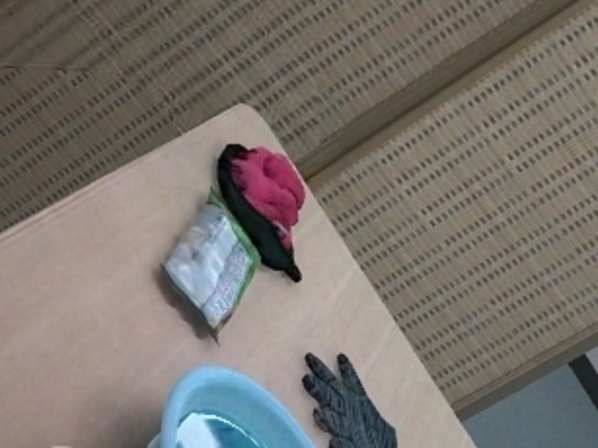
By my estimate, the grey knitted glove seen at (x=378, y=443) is 4.9 feet from the camera.
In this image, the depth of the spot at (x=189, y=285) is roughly 4.2 feet.
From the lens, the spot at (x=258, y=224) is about 4.9 feet away.
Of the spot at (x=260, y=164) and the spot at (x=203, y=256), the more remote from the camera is the spot at (x=260, y=164).
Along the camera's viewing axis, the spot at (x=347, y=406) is 4.8 feet out.
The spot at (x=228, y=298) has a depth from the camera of 4.3 feet.
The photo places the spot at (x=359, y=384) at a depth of 5.0 feet.
